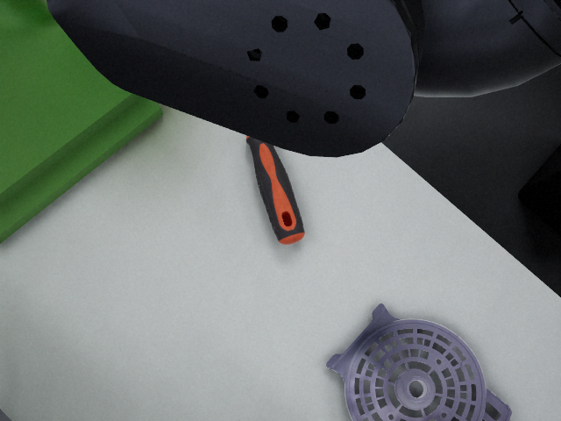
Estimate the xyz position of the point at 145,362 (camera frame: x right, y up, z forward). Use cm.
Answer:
(-11.4, -12.8, 56.7)

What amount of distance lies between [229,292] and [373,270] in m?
0.127

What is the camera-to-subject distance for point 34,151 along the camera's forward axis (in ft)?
1.814

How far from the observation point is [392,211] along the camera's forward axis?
59.8 cm

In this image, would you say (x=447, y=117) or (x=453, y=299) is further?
(x=447, y=117)

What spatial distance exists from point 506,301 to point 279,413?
21.9 centimetres

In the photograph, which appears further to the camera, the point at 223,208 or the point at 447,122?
the point at 447,122

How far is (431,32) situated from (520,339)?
403 millimetres

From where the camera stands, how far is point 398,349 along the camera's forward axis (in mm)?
561

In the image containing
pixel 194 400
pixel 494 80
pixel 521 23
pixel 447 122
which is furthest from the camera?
pixel 447 122

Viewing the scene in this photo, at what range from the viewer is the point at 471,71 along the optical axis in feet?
0.864

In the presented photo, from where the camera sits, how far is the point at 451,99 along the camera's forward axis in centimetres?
125.4

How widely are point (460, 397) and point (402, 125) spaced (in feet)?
2.435

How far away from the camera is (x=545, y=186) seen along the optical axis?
3.658ft

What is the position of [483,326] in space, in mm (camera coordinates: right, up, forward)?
(176, -101, 584)

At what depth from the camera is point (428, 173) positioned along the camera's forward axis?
1.228m

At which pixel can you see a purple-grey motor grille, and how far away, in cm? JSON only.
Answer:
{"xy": [351, 358], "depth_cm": 56.2}

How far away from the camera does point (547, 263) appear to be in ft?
3.966
